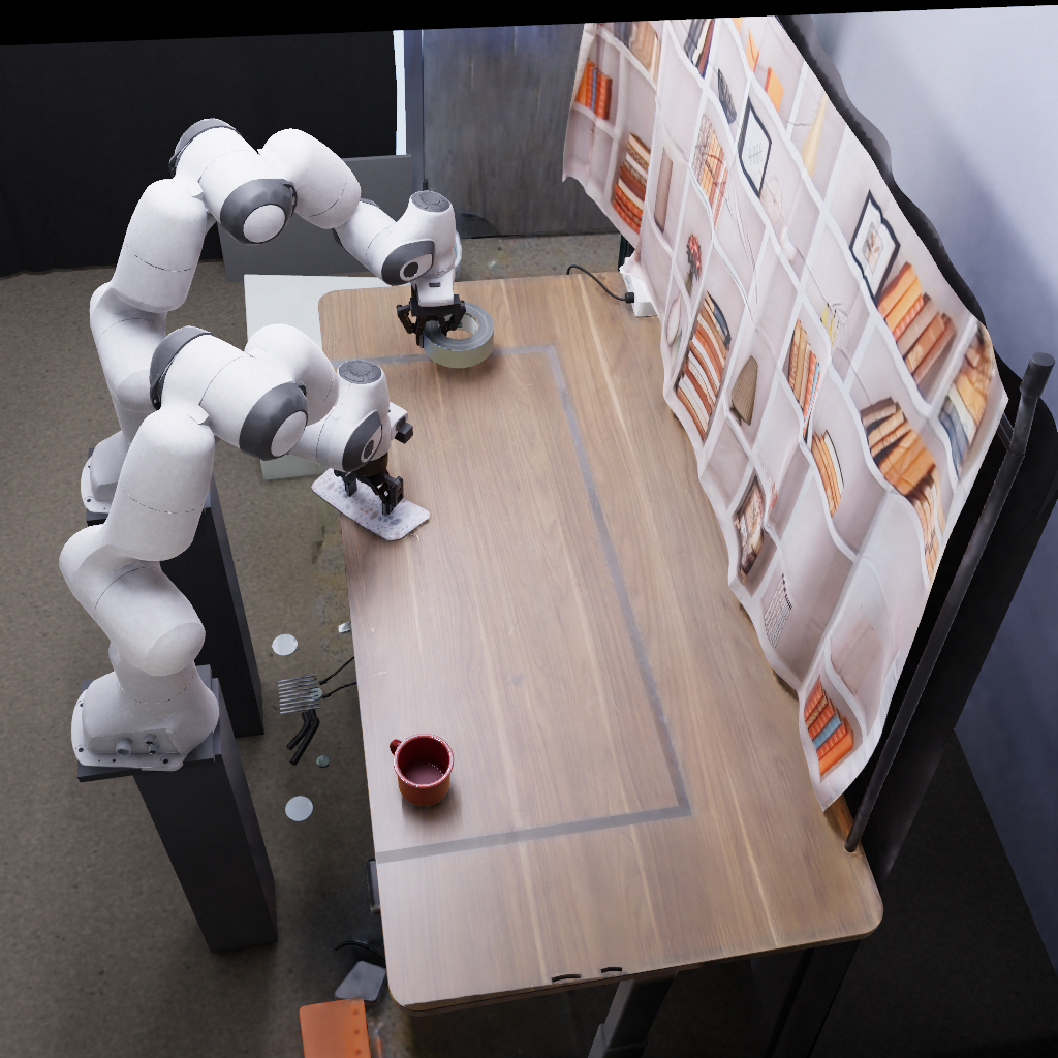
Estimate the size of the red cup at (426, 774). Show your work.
Actual span ≈ 11.0 cm
Endpoints: (417, 733), (433, 803)
Apparent span = sqrt((433 - 417)^2 + (803 - 733)^2) = 72 px
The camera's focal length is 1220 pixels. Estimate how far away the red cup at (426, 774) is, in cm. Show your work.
Depth = focal length * actual span / apparent span = 1220 * 11.0 / 72 = 186.4 cm
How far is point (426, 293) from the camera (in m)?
2.22
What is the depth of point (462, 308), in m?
2.35
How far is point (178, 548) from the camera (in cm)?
158.7
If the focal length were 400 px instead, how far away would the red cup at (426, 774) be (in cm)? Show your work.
Depth = focal length * actual span / apparent span = 400 * 11.0 / 72 = 61.1 cm
